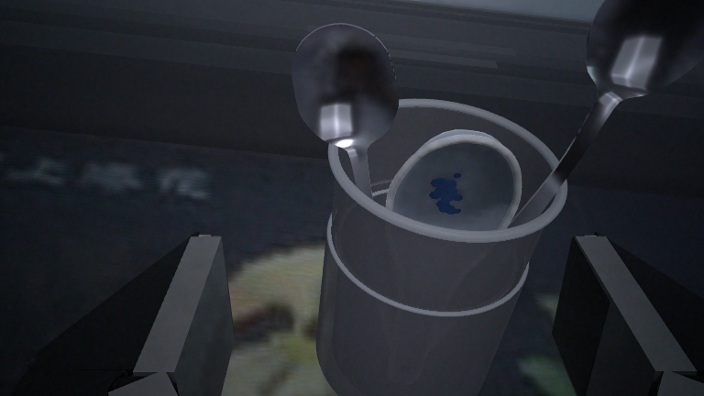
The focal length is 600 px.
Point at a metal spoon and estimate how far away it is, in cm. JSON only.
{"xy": [364, 103], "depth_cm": 19.4}
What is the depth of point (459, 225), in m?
0.21
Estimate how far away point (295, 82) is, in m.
0.18
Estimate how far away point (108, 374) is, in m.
0.09
